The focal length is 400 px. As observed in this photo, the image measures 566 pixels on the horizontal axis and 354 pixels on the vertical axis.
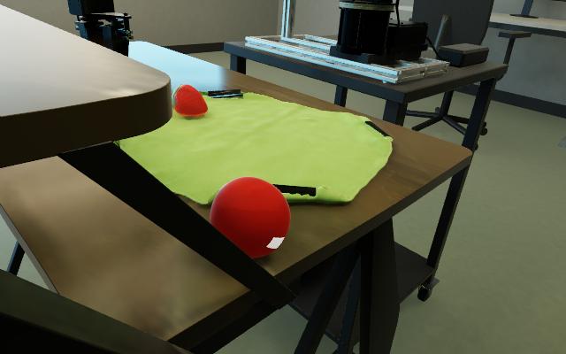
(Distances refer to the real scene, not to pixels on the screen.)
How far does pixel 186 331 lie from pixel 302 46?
2.559 feet

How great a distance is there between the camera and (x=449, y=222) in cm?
110.7

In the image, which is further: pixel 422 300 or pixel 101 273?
pixel 422 300

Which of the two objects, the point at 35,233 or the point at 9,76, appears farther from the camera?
the point at 35,233

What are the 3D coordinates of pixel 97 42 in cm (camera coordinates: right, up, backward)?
(-24.7, 18.0, -53.1)

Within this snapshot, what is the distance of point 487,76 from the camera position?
852 mm

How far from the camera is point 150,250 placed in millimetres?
265

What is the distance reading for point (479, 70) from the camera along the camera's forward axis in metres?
0.83

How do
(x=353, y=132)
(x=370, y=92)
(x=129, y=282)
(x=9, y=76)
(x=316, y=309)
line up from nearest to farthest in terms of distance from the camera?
(x=9, y=76), (x=129, y=282), (x=316, y=309), (x=353, y=132), (x=370, y=92)

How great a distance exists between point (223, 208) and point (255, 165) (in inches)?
5.85

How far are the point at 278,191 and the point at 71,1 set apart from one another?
15.79 inches

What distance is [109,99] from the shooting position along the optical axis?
134 mm

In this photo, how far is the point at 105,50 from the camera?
203 millimetres

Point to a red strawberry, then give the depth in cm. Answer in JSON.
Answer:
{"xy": [182, 94], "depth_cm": 47.6}

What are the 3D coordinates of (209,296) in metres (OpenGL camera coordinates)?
(-0.043, -0.070, -0.231)

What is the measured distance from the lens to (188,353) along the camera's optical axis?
0.21 meters

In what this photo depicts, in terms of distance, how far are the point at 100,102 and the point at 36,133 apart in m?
0.02

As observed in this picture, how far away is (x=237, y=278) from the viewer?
0.22m
